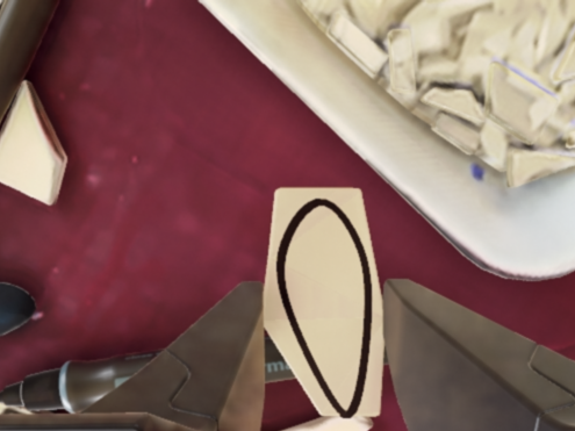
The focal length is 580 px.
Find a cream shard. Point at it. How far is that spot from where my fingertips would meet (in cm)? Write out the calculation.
Where the fingertips would meet: pixel (315, 307), depth ≈ 11.0 cm
Cream shard: pixel (28, 126), depth ≈ 17.1 cm
Forward = object depth - fingertip depth = 17.1 - 11.0 = 6.1 cm
Right of the fingertips ≈ -7.8 cm
Down from the fingertips ≈ -4.8 cm
Straight-line distance = √(forward² + right² + down²) = √(6.1² + (-7.8)² + (-4.8)²) = 11.0 cm
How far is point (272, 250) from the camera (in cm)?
10.7
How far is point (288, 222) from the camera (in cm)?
10.7
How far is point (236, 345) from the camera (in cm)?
7.6
